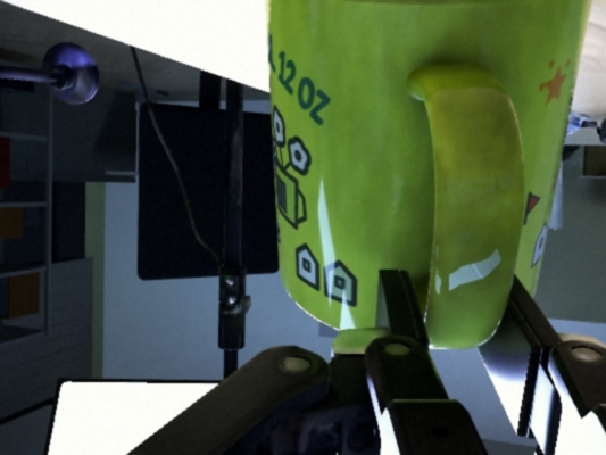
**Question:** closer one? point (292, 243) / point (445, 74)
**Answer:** Point (445, 74).

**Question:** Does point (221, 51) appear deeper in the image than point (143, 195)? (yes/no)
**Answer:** No.

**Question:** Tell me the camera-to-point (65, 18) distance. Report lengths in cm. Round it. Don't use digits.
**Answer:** Thirty-four centimetres.

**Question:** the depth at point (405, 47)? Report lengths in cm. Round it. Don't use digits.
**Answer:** Fifteen centimetres.

